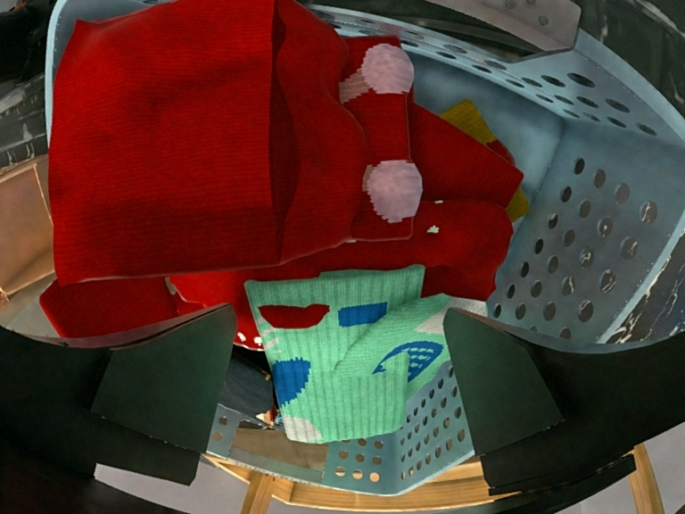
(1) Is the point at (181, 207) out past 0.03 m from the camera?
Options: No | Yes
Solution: Yes
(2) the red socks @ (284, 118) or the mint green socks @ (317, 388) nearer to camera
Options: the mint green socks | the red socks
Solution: the red socks
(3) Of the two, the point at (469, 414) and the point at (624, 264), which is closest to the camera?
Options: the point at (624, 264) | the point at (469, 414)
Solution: the point at (624, 264)
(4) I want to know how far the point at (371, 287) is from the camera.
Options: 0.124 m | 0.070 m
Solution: 0.124 m
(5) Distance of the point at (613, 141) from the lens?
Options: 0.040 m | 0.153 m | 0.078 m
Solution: 0.078 m
